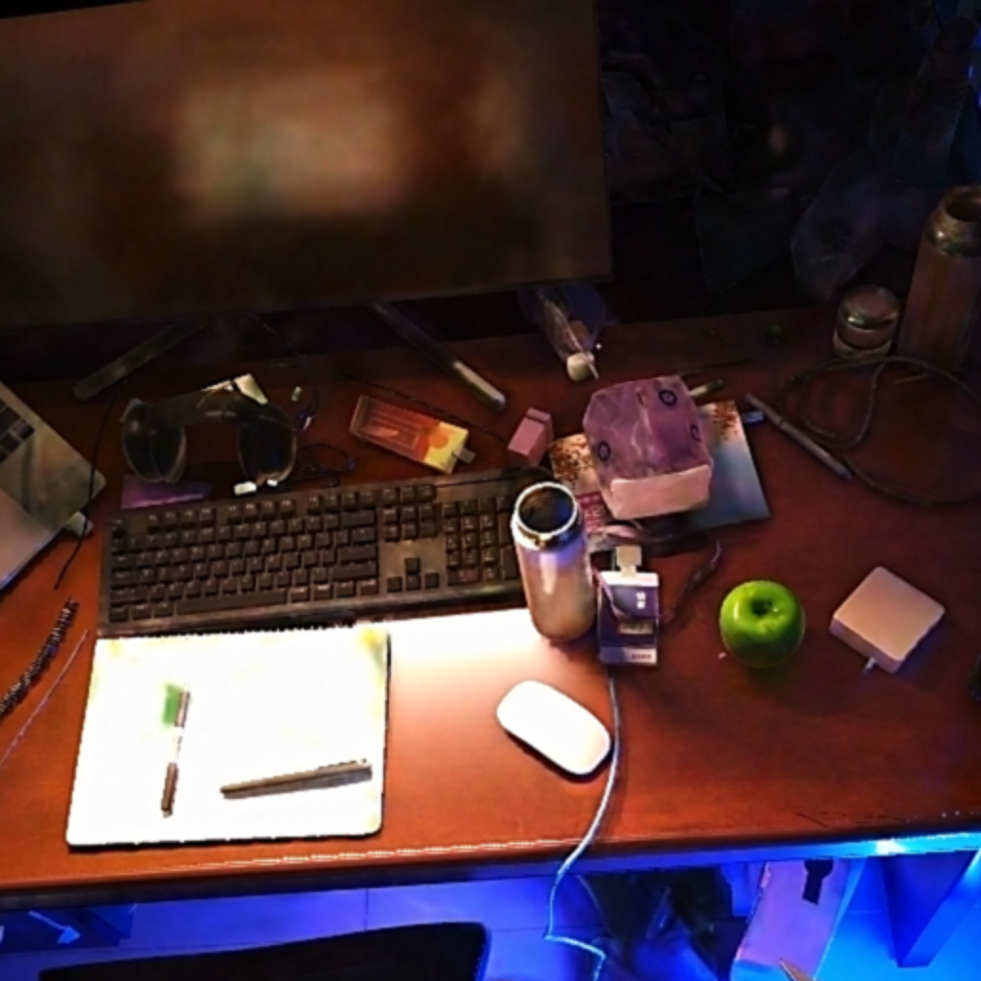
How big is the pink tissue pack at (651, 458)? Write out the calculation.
Real span ~ 14.0 cm
Edges: (632, 381), (665, 514)
Span in the image = sqrt((665 - 632)**2 + (514 - 381)**2) = 137 px
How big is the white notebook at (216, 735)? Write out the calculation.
Real span ~ 30.6 cm
Edges: (81, 741), (386, 728)
Span in the image = sqrt((386 - 81)**2 + (741 - 728)**2) = 305 px
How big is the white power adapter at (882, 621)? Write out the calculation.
Real span ~ 8.2 cm
Edges: (858, 650), (913, 586)
Span in the image = sqrt((913 - 858)**2 + (650 - 586)**2) = 84 px
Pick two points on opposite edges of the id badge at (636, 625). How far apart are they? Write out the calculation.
Real span ~ 5.9 cm
Edges: (598, 625), (658, 625)
Span in the image = 658 - 598 = 60 px
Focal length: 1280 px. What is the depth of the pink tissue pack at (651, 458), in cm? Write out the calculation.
Distance = focal length * real span / span in the image = 1280 * 14.0 / 137 = 130.8 cm
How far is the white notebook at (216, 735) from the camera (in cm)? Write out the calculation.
Distance = focal length * real span / span in the image = 1280 * 30.6 / 305 = 128.4 cm
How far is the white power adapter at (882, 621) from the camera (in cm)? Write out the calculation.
Distance = focal length * real span / span in the image = 1280 * 8.2 / 84 = 125.0 cm
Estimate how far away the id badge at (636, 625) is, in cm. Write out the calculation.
Distance = focal length * real span / span in the image = 1280 * 5.9 / 60 = 125.9 cm
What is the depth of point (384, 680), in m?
1.26
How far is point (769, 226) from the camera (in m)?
1.50
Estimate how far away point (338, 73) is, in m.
1.10
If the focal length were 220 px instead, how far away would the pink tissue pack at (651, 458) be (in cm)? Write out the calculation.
Distance = focal length * real span / span in the image = 220 * 14.0 / 137 = 22.5 cm
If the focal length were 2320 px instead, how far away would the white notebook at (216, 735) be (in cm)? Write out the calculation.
Distance = focal length * real span / span in the image = 2320 * 30.6 / 305 = 232.8 cm
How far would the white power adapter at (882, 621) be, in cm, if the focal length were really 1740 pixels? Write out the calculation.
Distance = focal length * real span / span in the image = 1740 * 8.2 / 84 = 169.9 cm
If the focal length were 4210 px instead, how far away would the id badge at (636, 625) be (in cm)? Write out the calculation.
Distance = focal length * real span / span in the image = 4210 * 5.9 / 60 = 414.0 cm
